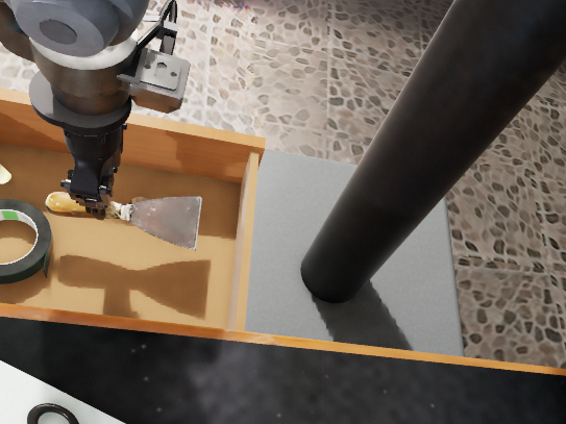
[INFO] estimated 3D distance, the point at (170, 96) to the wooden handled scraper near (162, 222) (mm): 238
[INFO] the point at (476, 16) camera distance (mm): 530
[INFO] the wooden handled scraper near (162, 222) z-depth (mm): 642
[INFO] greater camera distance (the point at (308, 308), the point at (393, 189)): point at (308, 308)
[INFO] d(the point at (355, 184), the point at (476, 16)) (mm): 324
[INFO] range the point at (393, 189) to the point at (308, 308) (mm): 387
